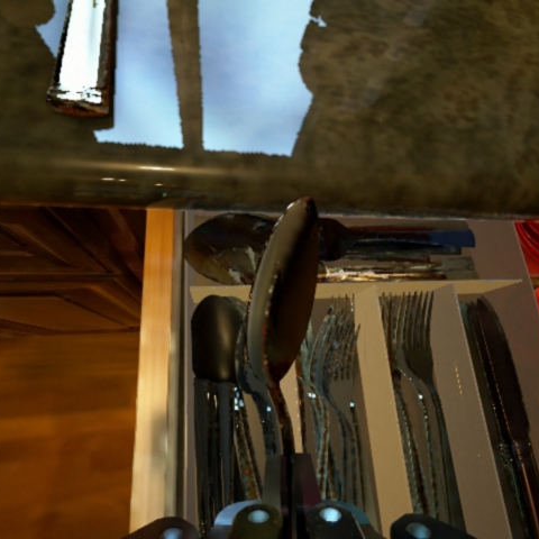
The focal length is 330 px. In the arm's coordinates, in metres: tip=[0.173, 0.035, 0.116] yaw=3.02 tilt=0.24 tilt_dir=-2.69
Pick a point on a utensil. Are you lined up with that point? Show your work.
Utensil: pixel (253, 455)
Going straight down, the gripper lands at: (247, 421)
Error right in the picture ≈ 0.003 m
Error up in the picture ≈ -0.020 m
Picture right, in the arm's axes = (cos(yaw), sin(yaw)) = (cos(3.02), sin(3.02)) = (-0.993, 0.121)
Picture up, in the arm's axes = (-sin(yaw), cos(yaw)) = (-0.121, -0.993)
Move = error right * picture right + error up * picture up = 0.003 * (-0.993, 0.121) + (-0.020) * (-0.121, -0.993) = (-0.001, 0.020) m
Goal = tip + move = (0.173, 0.035) + (-0.001, 0.020) = (0.172, 0.055) m
Length of the move = sqrt((-0.001)^2 + 0.020^2) = 0.02002 m
Lined up (within 0.02 m)? 0.02002 >= 0.02, so no
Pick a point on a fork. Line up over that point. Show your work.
Fork: pixel (325, 429)
Going straight down, the gripper lands at: (247, 421)
Error right in the picture ≈ 0.055 m
Error up in the picture ≈ -0.004 m
Picture right, in the arm's axes = (cos(yaw), sin(yaw)) = (cos(3.02), sin(3.02)) = (-0.993, 0.121)
Picture up, in the arm's axes = (-sin(yaw), cos(yaw)) = (-0.121, -0.993)
Move = error right * picture right + error up * picture up = 0.055 * (-0.993, 0.121) + (-0.004) * (-0.121, -0.993) = (-0.054, 0.011) m
Goal = tip + move = (0.173, 0.035) + (-0.054, 0.011) = (0.119, 0.046) m
Length of the move = sqrt((-0.054)^2 + 0.011^2) = 0.055 m
Lined up before moving (within 0.02 m)? 0.055 >= 0.02, so no
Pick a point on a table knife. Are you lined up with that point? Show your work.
Table knife: pixel (515, 427)
Going straight down, the gripper lands at: (247, 421)
Error right in the picture ≈ 0.222 m
Error up in the picture ≈ -0.008 m
Picture right, in the arm's axes = (cos(yaw), sin(yaw)) = (cos(3.02), sin(3.02)) = (-0.993, 0.121)
Picture up, in the arm's axes = (-sin(yaw), cos(yaw)) = (-0.121, -0.993)
Move = error right * picture right + error up * picture up = 0.222 * (-0.993, 0.121) + (-0.008) * (-0.121, -0.993) = (-0.219, 0.035) m
Goal = tip + move = (0.173, 0.035) + (-0.219, 0.035) = (-0.046, 0.070) m
Length of the move = sqrt((-0.219)^2 + 0.035^2) = 0.222 m
Lined up (within 0.02 m)? 0.222 >= 0.02, so no
